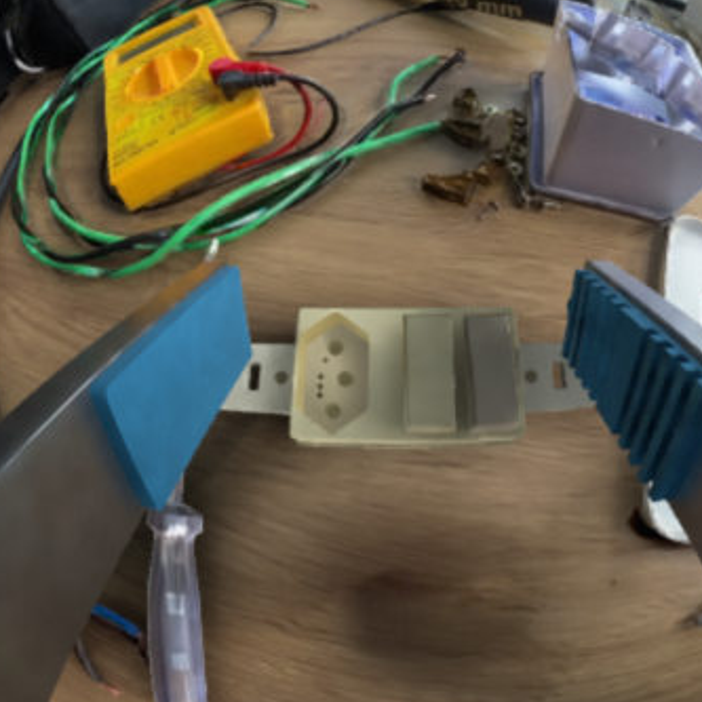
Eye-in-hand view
Input: how far away is pixel (675,98) from the camera in this shot
Answer in millimeters. Leave out the unit.
Output: 78
Input: Please compare the clear purple tester screwdriver at (165,652) and pixel (610,70) and say which is nearer to the camera.
Output: clear purple tester screwdriver at (165,652)
Input: Find the real distance, not the image one, between the whitish plastic blocks at (688,89) and the clear purple tester screwdriver at (165,652). Answer in millimeters. Leave out the unit.
Output: 233
Input: How far does the whitish plastic blocks at (688,89) lie from the point of view of this shot in millimeters? Leave out the unit.
Output: 76
